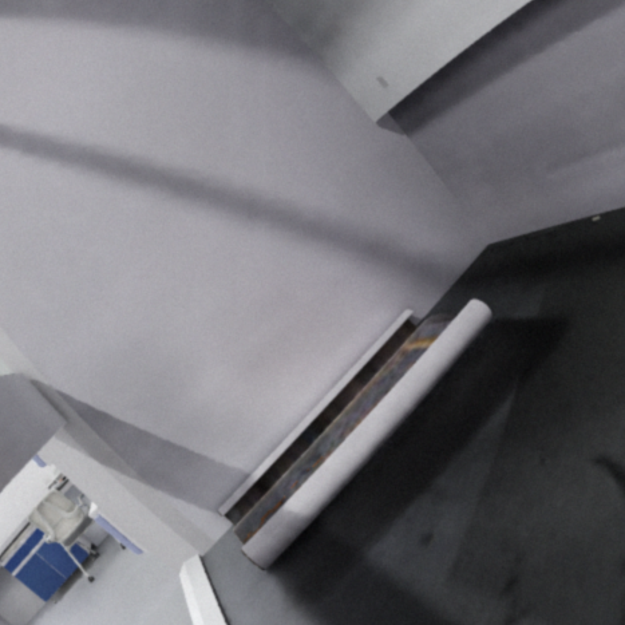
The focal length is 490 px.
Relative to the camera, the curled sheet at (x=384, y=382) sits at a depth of 25.3 inches.
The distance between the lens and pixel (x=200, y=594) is 20.9 inches.
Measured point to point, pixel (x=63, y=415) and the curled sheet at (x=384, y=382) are 17.3 inches apart.
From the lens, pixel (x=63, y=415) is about 23.2 inches away.
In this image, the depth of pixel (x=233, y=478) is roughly 26.1 inches.
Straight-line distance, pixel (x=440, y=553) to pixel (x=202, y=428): 15.9 inches.
